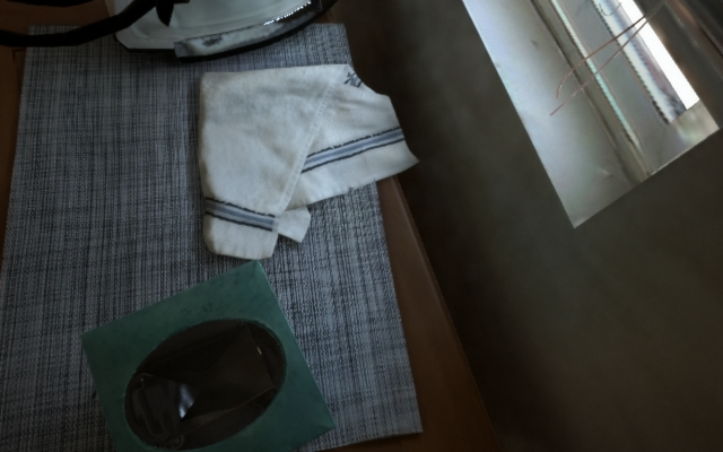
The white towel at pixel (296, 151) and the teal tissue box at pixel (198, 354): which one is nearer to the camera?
The teal tissue box
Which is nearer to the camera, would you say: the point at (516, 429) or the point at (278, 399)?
The point at (278, 399)
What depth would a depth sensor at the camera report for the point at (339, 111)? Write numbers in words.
Five hundred seven millimetres
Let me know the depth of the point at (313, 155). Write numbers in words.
Four hundred eighty-two millimetres
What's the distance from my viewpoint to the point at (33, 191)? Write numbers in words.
Four hundred twenty-eight millimetres
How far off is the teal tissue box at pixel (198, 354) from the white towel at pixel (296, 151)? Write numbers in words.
Two hundred forty-nine millimetres
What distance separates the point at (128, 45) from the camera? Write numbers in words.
Four hundred sixty-nine millimetres
